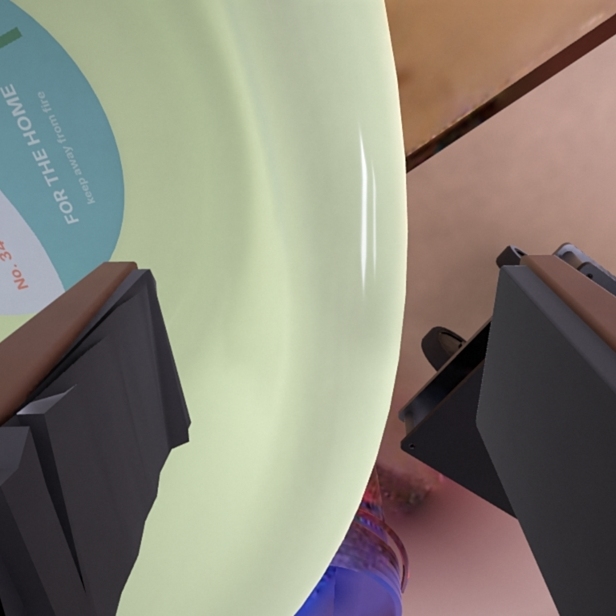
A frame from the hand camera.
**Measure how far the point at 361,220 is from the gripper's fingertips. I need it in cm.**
1.9 centimetres

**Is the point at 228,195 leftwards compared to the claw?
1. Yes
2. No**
1

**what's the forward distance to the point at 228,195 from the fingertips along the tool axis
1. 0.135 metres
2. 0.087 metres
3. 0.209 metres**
1

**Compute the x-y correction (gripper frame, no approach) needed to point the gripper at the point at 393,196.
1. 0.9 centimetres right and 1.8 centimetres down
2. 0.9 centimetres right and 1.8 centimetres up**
2

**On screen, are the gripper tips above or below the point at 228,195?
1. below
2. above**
1

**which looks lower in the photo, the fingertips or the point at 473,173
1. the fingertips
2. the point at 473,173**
1

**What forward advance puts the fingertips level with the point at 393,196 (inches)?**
0.5 inches

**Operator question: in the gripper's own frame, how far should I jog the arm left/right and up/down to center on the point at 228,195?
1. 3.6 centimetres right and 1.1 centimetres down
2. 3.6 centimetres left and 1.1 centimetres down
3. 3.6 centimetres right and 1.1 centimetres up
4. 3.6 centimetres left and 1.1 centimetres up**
2

